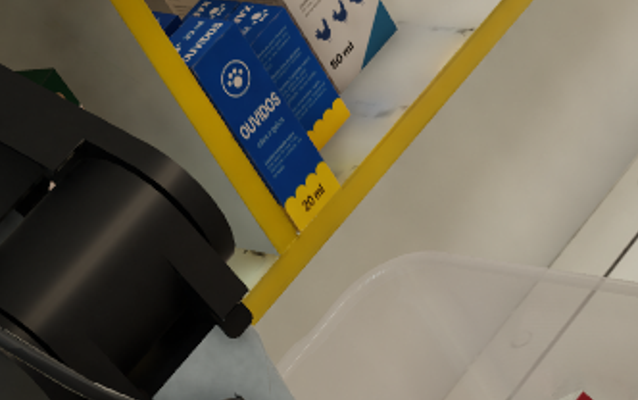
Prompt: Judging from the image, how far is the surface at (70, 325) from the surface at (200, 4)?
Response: 22.9 inches

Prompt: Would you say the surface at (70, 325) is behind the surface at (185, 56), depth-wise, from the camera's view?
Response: no

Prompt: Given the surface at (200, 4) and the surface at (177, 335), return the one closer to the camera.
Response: the surface at (177, 335)

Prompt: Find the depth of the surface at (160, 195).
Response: 33.6 inches

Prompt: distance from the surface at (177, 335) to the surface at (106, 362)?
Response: 2.0 inches

